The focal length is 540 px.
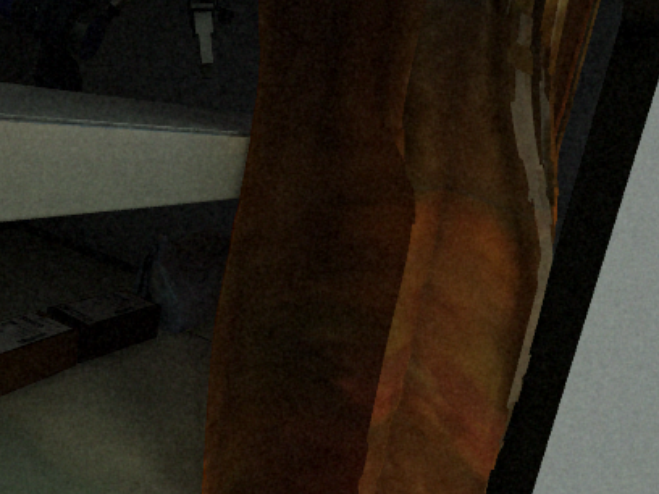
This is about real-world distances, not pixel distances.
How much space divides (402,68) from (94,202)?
311 millimetres

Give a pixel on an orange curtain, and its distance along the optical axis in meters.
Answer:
[493,270], 0.669 meters

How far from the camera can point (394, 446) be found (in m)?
0.81

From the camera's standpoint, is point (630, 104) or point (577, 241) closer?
point (630, 104)

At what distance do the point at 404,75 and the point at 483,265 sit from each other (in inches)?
11.10

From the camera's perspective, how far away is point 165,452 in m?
0.59

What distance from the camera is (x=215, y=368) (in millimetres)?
471

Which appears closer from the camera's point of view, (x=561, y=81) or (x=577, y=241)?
(x=577, y=241)

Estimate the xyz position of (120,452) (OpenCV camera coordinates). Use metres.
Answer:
(-0.228, 0.224, 0.578)

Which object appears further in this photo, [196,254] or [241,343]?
[196,254]

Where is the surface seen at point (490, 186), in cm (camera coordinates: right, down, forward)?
(19.0, -7.3, 66.7)

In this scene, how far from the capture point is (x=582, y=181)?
2.557 ft

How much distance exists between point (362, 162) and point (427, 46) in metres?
0.27

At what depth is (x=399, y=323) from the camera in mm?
732

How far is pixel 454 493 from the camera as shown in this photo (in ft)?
2.37

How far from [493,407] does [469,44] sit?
0.45m

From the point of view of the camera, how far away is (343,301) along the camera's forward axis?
0.50m

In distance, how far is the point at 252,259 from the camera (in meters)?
0.48
